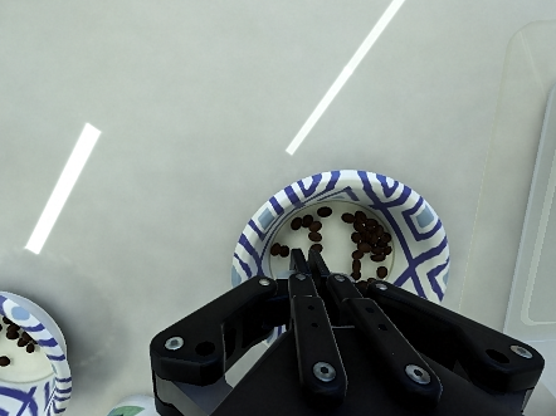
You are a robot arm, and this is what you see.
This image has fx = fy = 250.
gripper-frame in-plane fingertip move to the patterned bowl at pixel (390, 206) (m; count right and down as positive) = 0.058, -0.036
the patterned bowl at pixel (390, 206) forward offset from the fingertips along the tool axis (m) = 0.008
